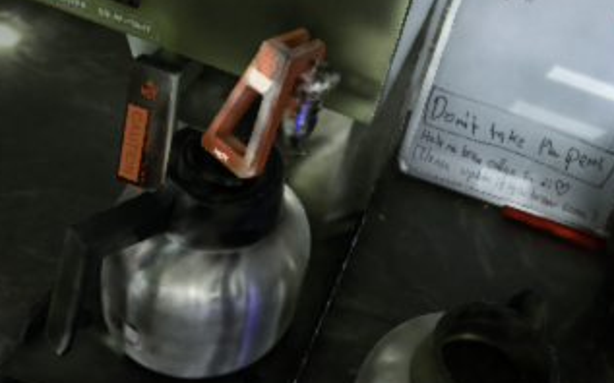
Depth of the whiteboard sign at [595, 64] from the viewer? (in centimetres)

Roughly 73.9 cm

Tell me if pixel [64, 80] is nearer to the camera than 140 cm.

Yes

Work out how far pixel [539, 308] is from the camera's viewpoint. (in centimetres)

Roughly 51.0 cm

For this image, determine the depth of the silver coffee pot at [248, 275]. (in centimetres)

Roughly 52.8 cm

